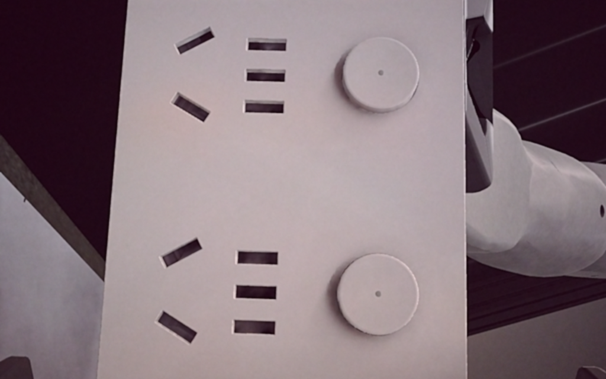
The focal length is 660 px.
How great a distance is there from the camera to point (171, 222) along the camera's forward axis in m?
0.12

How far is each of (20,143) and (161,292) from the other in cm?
150.8

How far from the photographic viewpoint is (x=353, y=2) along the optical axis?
0.434 ft

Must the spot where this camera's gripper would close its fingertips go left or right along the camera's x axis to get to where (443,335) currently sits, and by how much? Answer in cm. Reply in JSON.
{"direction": "right", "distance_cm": 2.6}

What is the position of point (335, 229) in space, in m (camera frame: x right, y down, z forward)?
(0.006, 0.008, 0.125)

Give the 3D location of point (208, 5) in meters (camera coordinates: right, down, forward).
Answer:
(-0.019, -0.037, 0.133)

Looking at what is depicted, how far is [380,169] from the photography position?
4.97 inches

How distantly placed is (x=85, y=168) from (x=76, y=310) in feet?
4.16

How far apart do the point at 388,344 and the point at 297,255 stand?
0.076ft

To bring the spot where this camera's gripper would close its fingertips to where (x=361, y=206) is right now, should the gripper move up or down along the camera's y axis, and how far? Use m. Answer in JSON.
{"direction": "up", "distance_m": 0.030}

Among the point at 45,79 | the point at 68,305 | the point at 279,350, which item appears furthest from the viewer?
the point at 45,79

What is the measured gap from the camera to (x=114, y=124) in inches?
59.18

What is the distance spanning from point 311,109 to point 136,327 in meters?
0.05

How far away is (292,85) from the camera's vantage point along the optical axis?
130 millimetres

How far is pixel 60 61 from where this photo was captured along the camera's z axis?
139.8cm

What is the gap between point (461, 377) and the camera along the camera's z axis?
119mm

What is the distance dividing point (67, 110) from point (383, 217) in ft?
4.78

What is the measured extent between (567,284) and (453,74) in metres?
1.39

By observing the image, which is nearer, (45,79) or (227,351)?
(227,351)

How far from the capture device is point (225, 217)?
125 millimetres

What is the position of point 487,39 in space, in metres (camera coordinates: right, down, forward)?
(0.059, -0.048, 0.211)

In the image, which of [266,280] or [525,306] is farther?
[525,306]

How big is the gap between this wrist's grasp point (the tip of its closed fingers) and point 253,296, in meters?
0.02

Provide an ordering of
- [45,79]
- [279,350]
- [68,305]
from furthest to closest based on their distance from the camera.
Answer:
[45,79] > [68,305] > [279,350]

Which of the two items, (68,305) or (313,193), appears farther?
(68,305)

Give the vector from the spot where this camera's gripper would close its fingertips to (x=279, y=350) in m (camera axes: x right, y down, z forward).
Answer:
(-0.004, -0.004, 0.011)

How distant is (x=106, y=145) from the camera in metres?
1.54
